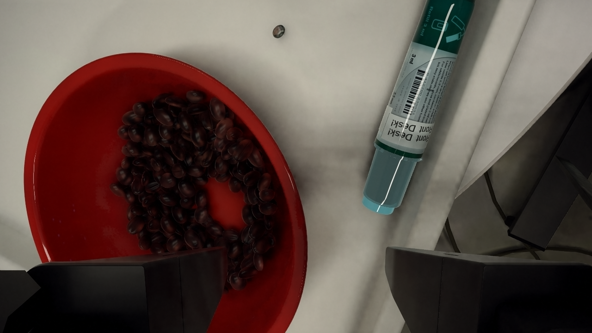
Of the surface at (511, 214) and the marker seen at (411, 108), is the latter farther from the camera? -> No.
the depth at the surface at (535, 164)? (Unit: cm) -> 86.8 cm.
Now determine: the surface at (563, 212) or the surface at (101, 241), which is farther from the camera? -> The surface at (563, 212).
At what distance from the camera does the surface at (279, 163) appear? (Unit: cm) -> 18.3 cm.
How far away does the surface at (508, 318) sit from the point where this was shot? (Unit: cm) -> 9.7 cm.
